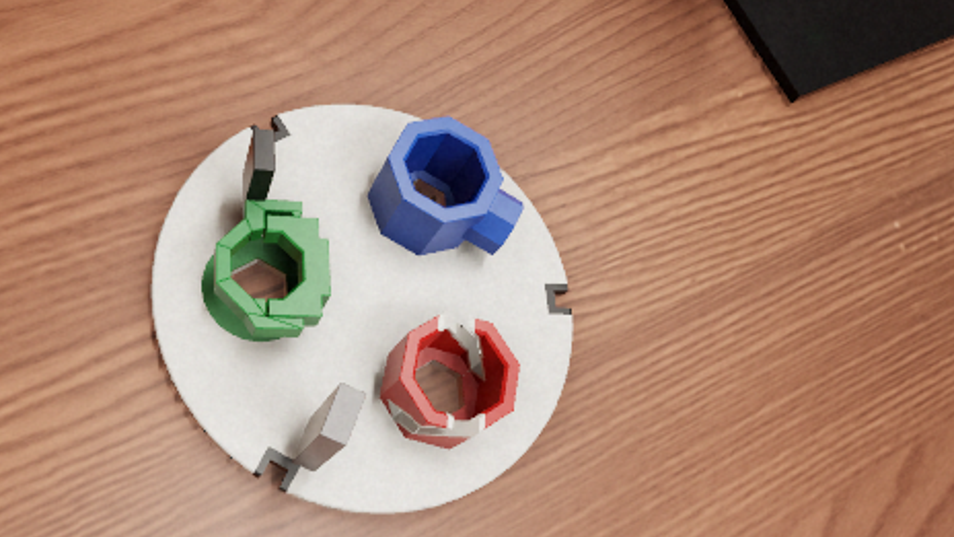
### Would the white disc go between two walls 7.4 inches apart?
Yes

### What's the distance from my viewpoint to the white disc? Report lengths in inches. Digits only.
11.2

